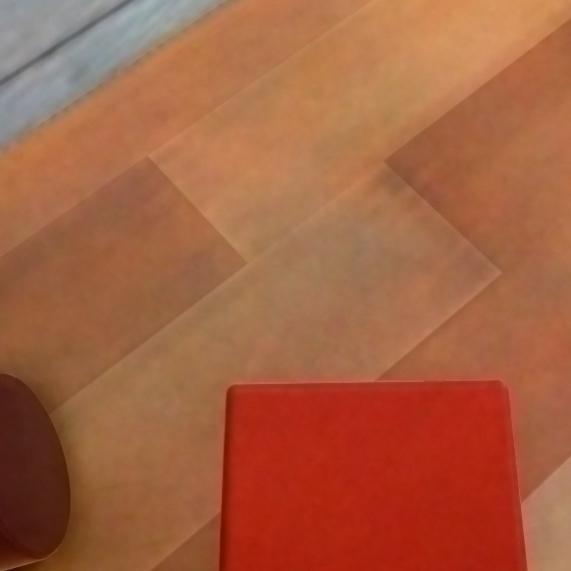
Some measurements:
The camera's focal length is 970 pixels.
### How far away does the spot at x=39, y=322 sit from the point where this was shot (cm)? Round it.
17 centimetres.

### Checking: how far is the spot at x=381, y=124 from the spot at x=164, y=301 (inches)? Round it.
2 inches.

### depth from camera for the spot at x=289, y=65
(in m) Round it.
0.19 metres.

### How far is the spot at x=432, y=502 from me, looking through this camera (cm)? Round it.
9 centimetres.

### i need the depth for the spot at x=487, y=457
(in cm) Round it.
9 centimetres.

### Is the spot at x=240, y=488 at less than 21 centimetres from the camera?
Yes.

